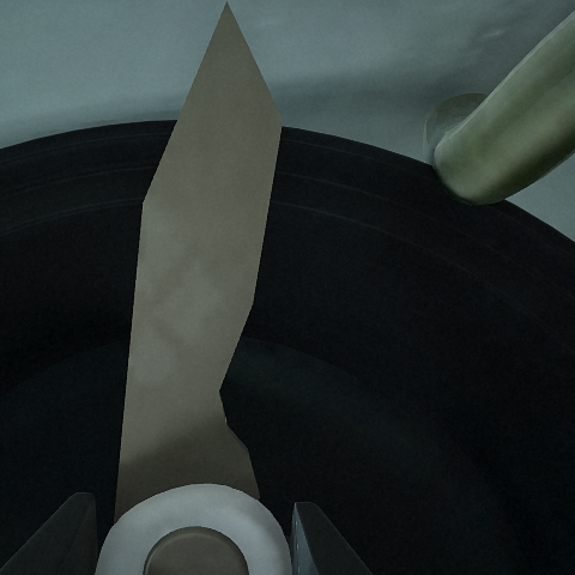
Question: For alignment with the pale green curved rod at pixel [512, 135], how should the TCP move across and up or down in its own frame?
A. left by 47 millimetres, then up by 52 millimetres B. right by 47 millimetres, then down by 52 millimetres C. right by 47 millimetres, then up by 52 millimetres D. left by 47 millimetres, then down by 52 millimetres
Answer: C. right by 47 millimetres, then up by 52 millimetres

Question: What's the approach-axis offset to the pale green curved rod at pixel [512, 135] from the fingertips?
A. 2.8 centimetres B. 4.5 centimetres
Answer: A. 2.8 centimetres

